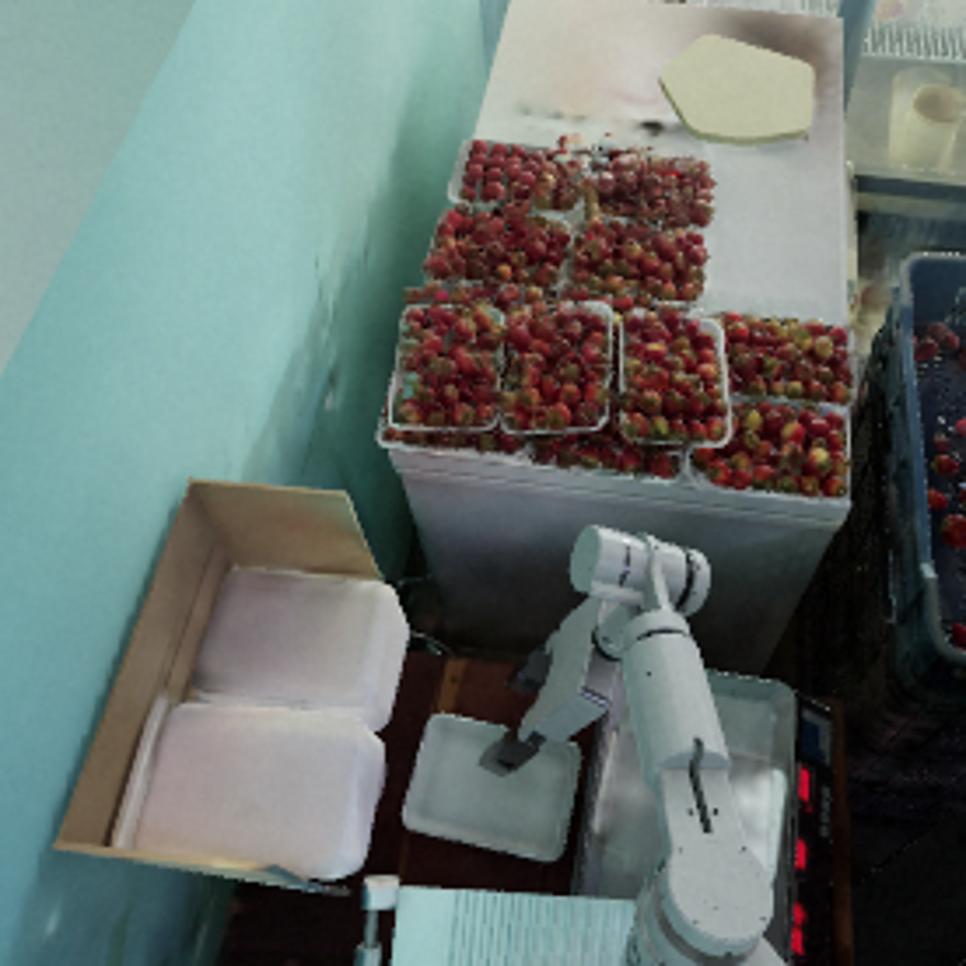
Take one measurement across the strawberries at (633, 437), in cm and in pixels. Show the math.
Physical size ~ 21.3 cm
Endpoints: (532, 427), (692, 444)
Size in the image = sqrt((692 - 532)**2 + (444 - 427)**2) = 161 px
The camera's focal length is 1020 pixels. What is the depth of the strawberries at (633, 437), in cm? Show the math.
Depth = focal length * physical size / size in the image = 1020 * 21.3 / 161 = 134.9 cm
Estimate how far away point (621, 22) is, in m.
1.937
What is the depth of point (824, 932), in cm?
123.1
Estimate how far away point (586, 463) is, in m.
1.378
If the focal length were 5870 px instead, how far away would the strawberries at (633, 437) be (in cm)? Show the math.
Depth = focal length * physical size / size in the image = 5870 * 21.3 / 161 = 776.6 cm
